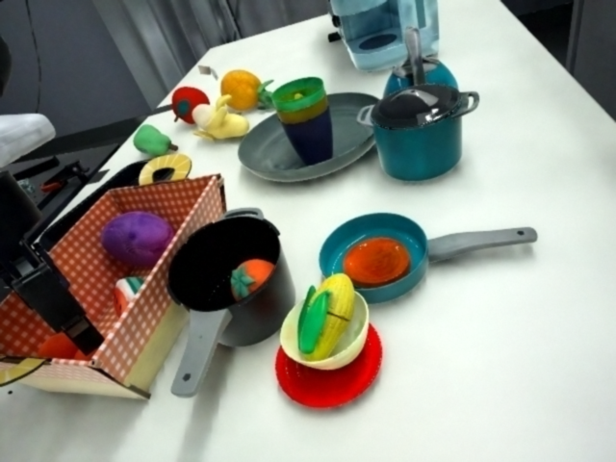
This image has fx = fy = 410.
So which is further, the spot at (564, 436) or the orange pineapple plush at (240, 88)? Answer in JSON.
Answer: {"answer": "orange pineapple plush at (240, 88)"}
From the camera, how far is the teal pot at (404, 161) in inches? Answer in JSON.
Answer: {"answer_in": 20.5}
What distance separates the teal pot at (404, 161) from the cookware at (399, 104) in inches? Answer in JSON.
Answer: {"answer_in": 2.8}
